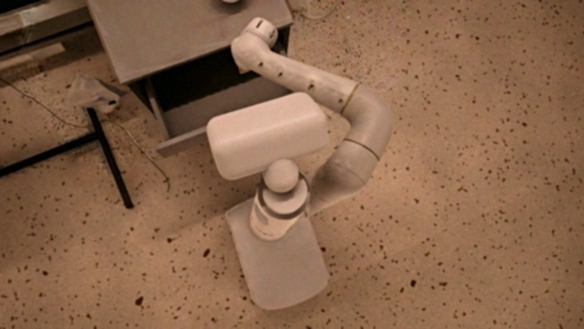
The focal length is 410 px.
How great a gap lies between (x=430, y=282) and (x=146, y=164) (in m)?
1.543

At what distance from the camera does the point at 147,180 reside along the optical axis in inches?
80.08

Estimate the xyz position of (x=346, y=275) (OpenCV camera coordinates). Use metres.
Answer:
(0.269, 0.548, 2.018)

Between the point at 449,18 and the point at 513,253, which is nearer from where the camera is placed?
the point at 513,253

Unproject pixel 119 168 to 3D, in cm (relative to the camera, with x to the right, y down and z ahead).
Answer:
(-86.1, 2.1, 203.5)

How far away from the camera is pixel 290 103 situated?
810mm

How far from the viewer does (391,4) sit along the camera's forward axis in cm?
229.2

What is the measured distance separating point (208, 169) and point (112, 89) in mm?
580

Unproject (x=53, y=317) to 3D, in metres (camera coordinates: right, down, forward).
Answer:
(-1.111, 0.710, 1.897)

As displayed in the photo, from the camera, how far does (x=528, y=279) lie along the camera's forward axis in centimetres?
207.4

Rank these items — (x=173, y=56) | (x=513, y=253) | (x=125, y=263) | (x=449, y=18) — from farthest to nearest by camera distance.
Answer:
(x=449, y=18)
(x=513, y=253)
(x=125, y=263)
(x=173, y=56)

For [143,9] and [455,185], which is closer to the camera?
[143,9]

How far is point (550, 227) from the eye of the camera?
212.9 cm

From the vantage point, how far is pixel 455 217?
6.905ft

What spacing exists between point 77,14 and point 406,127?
1662 millimetres

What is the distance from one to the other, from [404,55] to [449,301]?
1.305 metres

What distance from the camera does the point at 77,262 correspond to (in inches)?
76.59

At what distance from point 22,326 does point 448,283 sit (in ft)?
6.699

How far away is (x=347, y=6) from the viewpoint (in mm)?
2272

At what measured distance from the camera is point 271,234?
1.442 meters

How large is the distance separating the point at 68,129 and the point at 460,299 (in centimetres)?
214.1

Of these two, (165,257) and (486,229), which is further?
(486,229)

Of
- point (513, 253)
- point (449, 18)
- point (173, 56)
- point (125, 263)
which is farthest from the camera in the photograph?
point (449, 18)
